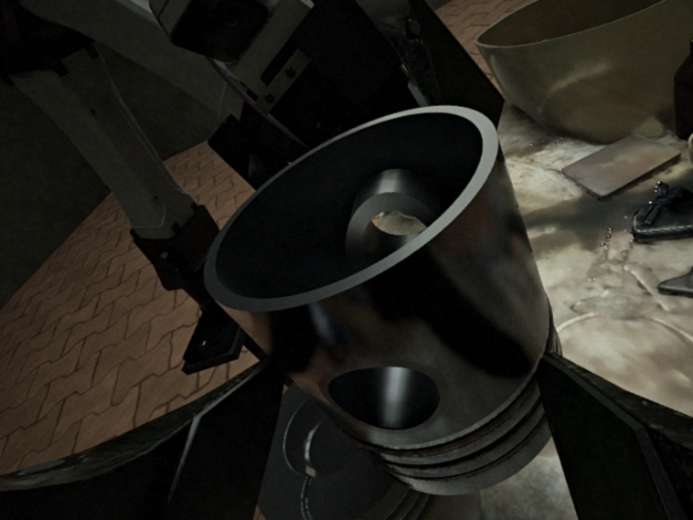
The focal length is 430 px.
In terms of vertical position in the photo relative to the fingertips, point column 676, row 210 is further up.
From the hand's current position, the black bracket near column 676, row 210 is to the right.
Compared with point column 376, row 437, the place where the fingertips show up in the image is higher.
